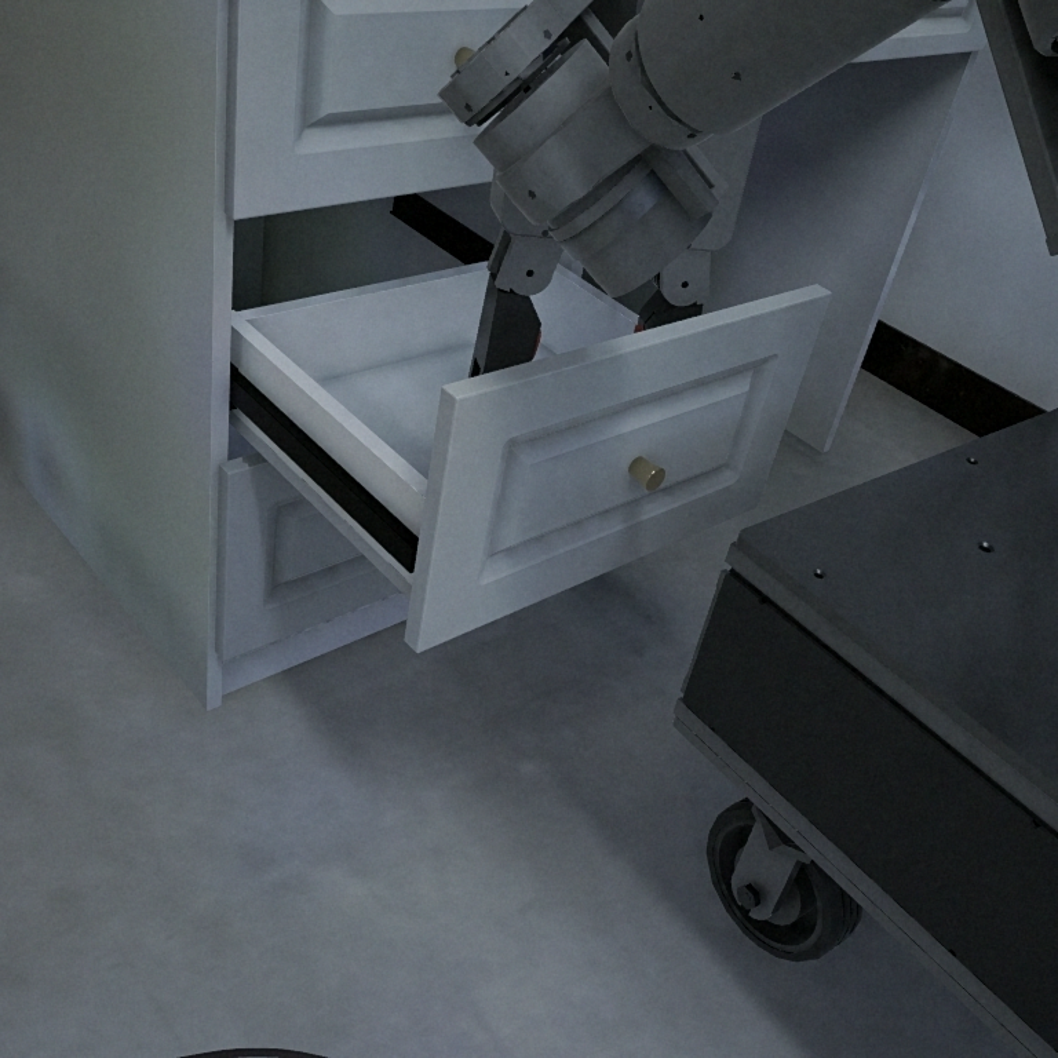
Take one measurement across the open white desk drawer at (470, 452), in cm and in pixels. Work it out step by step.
Actual size ≈ 41.7 cm
Endpoints: (294, 487), (797, 390)
Size in the image = √((797 − 294)² + (487 − 390)²) = 512 px
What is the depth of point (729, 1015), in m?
1.012
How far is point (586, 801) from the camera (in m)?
1.174
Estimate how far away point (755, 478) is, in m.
1.061
